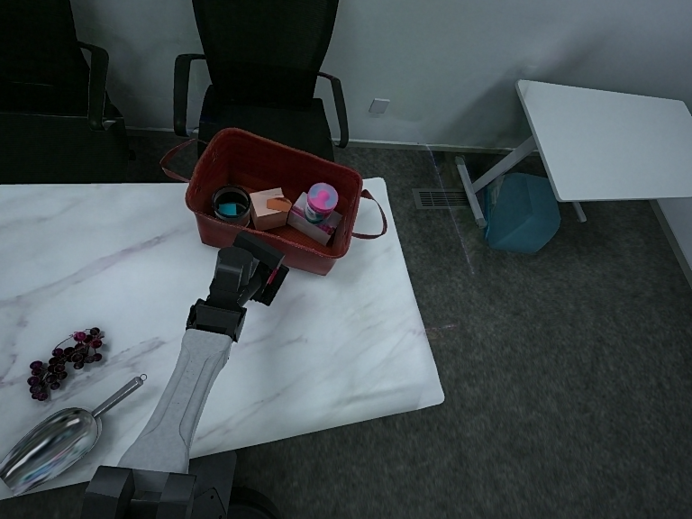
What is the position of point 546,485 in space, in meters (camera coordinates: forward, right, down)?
(1.596, 1.020, 1.148)

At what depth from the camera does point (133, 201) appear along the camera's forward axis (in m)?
0.792

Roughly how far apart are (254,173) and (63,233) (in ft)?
1.501

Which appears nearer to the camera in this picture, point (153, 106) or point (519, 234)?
point (153, 106)

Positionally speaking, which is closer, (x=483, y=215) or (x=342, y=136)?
(x=342, y=136)

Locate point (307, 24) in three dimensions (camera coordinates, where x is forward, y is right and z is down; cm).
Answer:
(107.4, -13.1, -80.3)

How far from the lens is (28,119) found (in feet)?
3.491

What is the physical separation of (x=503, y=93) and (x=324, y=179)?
147.6 centimetres

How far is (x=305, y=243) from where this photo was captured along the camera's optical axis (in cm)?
87.4

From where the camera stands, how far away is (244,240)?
1.858 ft

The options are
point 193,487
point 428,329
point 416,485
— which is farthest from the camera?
point 428,329

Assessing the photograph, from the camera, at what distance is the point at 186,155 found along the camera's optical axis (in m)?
1.638

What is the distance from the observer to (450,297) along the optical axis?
1798 millimetres

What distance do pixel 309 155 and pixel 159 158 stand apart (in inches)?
47.78

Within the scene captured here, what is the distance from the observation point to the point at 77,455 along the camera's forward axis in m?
0.599

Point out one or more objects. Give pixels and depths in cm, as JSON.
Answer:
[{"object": "silver metal scoop", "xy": [31, 451], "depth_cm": 58.6}, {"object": "dark red grapes", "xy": [59, 369], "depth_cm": 61.1}, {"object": "pale pink box", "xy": [272, 214], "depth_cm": 78.3}, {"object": "white box", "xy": [295, 220], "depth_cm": 83.8}]

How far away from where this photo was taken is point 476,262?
1930 millimetres

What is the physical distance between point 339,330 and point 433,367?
28.6 centimetres
